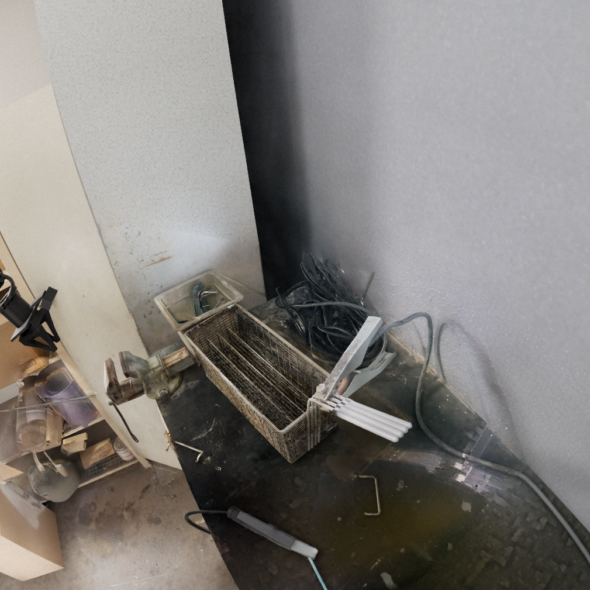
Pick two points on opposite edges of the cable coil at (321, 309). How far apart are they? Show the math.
Real size ~ 19.3 cm
Edge pixels: (299, 333), (345, 284)
Size in pixels = sqrt((345 - 299)**2 + (333 - 284)**2) = 67 px
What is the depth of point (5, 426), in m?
1.58
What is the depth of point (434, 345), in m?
0.85
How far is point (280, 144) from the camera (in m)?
1.13
